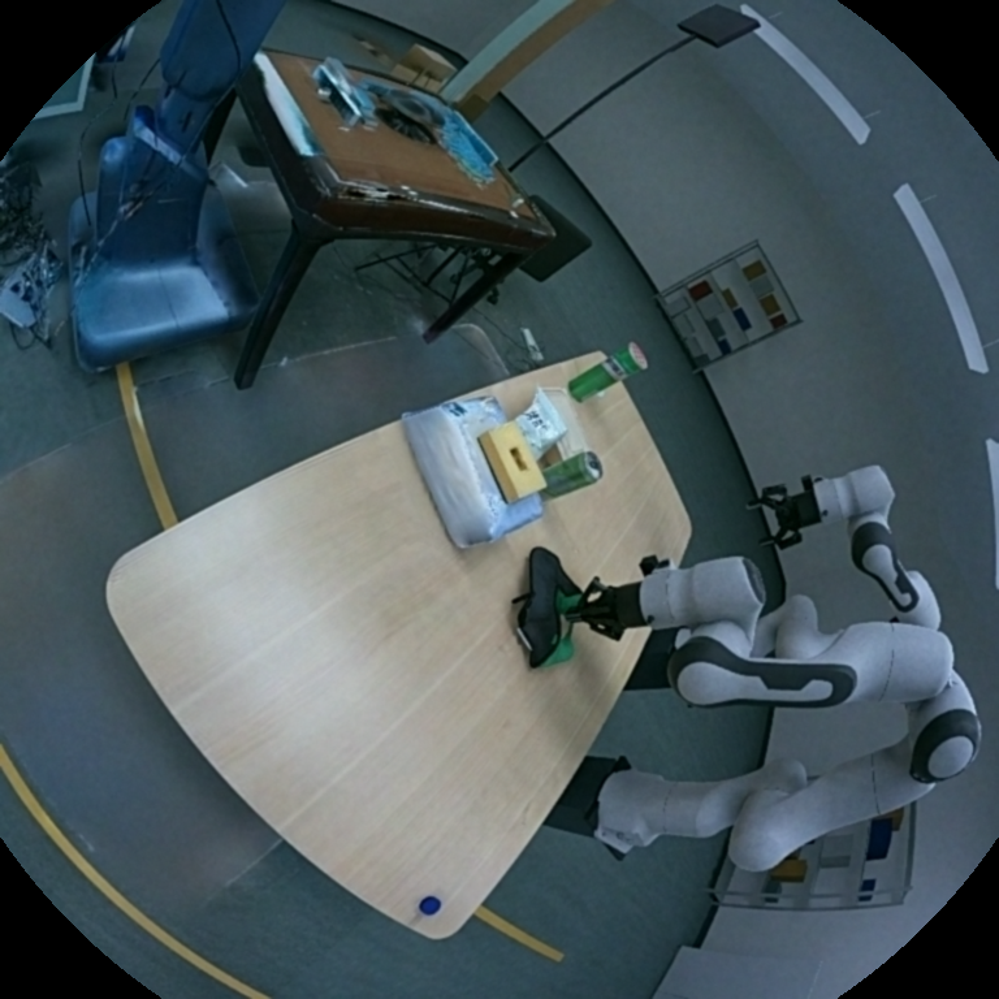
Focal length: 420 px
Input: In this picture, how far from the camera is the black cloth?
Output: 72.5cm.
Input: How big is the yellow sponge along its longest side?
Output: 10.3cm.
